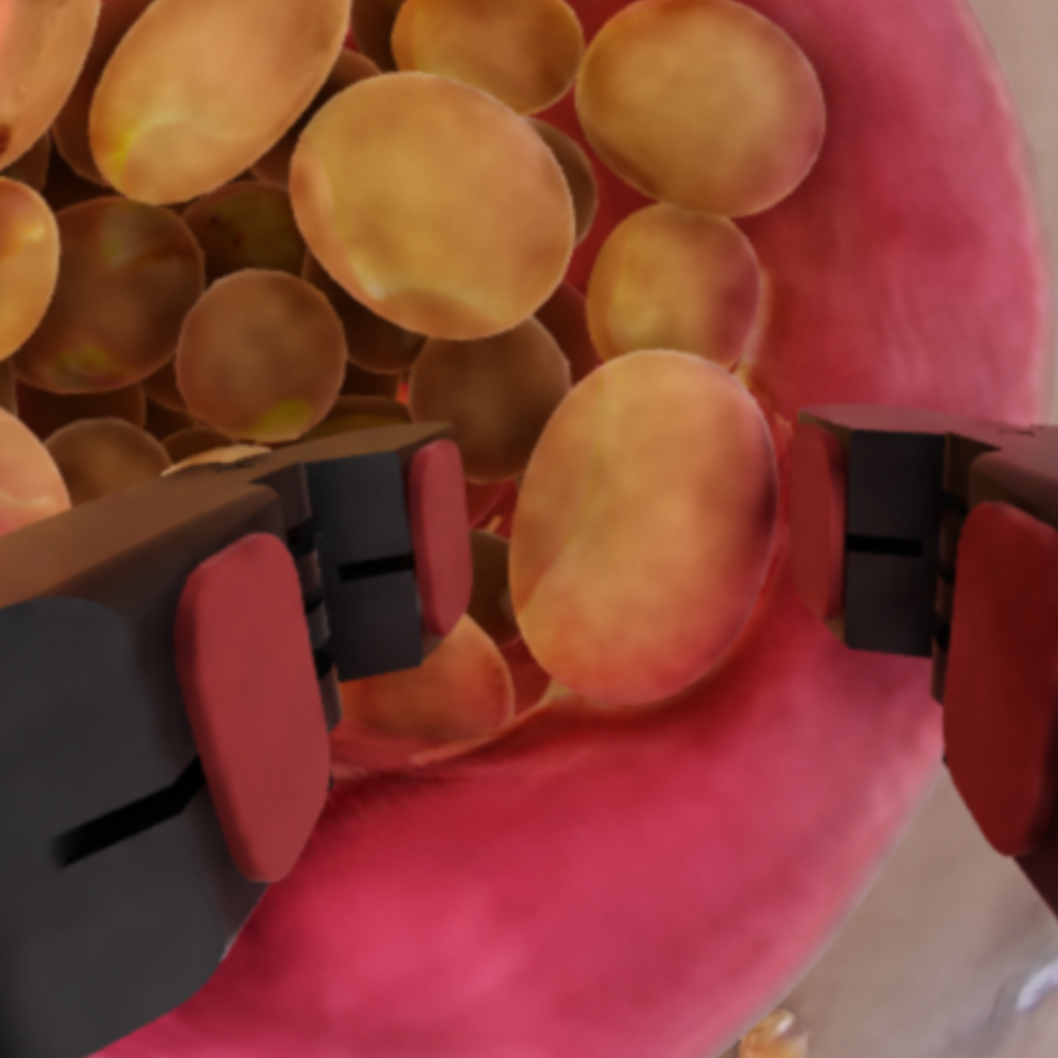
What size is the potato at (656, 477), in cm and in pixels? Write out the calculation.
Physical size ≈ 8.1 cm
Edge pixels: (600, 702), (687, 355)
Size in pixels = √((687 − 600)² + (702 − 355)²) = 358 px
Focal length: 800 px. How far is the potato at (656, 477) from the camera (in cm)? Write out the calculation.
Depth = focal length × physical size / size in pixels = 800 × 8.1 / 358 = 18.1 cm
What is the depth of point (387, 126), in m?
0.14
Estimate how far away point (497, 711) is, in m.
0.18
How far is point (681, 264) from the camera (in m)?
0.19
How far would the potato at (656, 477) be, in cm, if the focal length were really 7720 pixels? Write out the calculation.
Depth = focal length × physical size / size in pixels = 7720 × 8.1 / 358 = 174.7 cm
